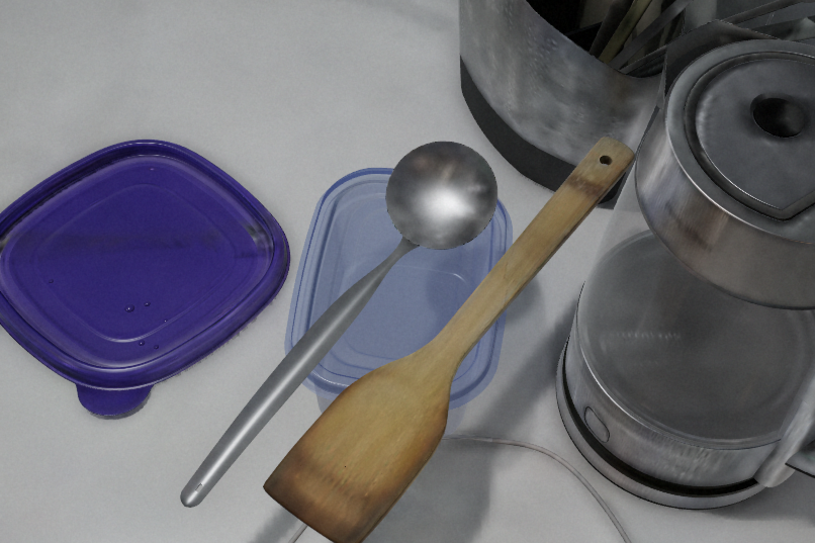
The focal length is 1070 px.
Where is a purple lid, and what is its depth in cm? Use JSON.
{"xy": [130, 314], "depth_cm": 66.1}
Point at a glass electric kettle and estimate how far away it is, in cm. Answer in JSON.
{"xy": [739, 224], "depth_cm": 45.1}
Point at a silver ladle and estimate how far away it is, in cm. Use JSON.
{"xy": [457, 187], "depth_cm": 63.4}
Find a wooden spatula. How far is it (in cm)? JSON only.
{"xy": [377, 448], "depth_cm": 54.0}
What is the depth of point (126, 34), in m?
0.788
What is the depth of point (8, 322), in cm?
64.2
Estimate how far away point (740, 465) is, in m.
0.596
